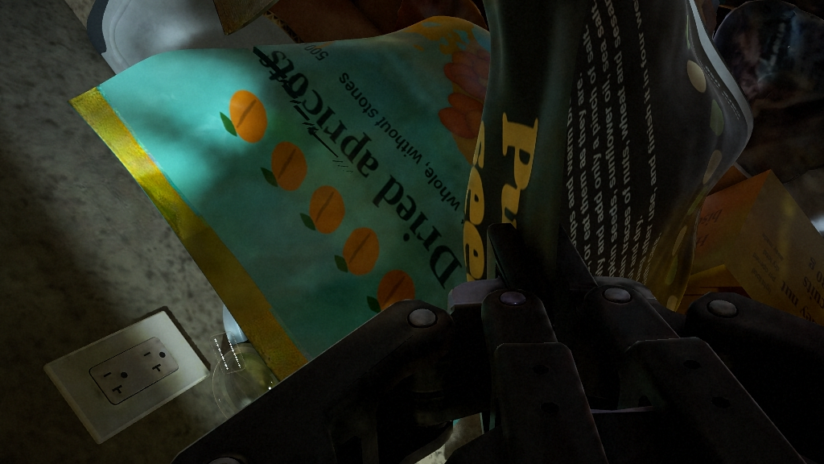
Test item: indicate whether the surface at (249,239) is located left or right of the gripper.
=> left
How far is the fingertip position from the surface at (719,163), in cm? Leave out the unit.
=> 15.2
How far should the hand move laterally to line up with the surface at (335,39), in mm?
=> left: 73
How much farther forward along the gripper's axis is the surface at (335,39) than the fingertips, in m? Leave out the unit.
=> 0.348
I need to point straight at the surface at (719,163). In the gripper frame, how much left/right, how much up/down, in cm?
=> right: 10.5, down: 1.1
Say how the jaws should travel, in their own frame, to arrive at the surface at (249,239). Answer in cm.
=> left: 10.5, down: 6.1, forward: 15.0
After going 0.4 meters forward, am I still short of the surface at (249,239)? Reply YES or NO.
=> NO
